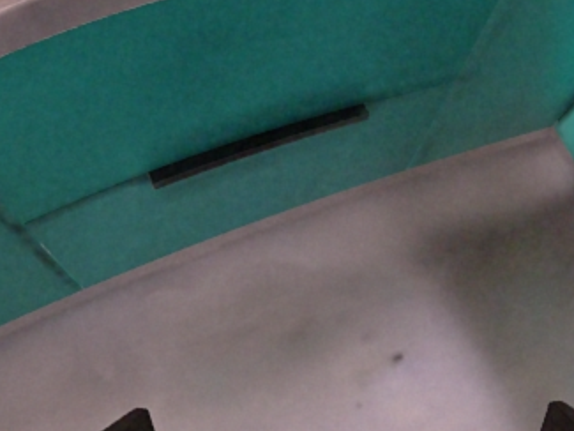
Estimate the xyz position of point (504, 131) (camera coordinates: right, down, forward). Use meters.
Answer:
(0.454, -0.190, 1.049)

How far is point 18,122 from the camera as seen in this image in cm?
48.7

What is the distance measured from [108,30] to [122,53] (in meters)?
0.036

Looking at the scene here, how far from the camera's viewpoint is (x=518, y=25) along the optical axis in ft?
2.261

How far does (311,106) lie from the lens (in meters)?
0.703

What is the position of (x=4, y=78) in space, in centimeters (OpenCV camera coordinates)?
(-25.8, -13.3, 43.0)

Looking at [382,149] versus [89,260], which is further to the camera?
[382,149]

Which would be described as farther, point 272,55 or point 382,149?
point 382,149

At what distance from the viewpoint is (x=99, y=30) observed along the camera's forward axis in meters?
0.440

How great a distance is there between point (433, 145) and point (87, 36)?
0.708m

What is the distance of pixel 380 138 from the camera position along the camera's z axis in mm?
869

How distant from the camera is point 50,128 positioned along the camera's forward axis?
1.699 feet

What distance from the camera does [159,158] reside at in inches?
26.02

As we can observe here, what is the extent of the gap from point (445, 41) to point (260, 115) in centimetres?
26.8

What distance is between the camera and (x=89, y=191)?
65.2 centimetres

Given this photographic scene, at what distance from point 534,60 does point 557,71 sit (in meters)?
0.105
